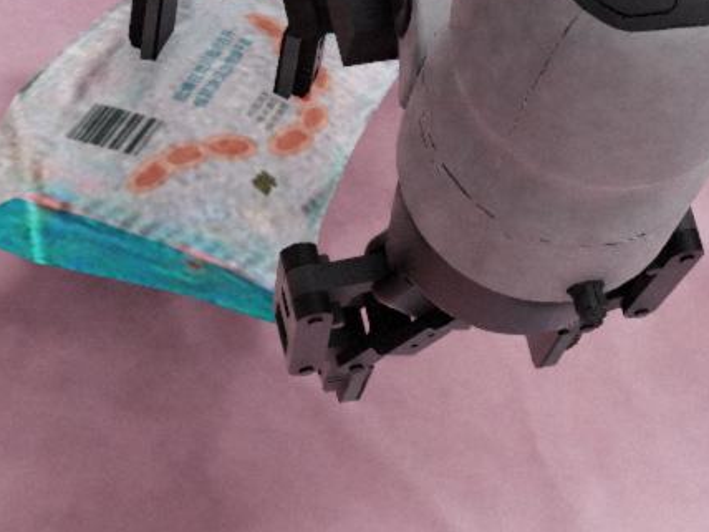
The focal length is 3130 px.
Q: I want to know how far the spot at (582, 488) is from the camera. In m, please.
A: 1.2 m
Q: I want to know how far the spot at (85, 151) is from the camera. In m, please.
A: 1.2 m
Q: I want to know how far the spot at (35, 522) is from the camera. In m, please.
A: 1.2 m
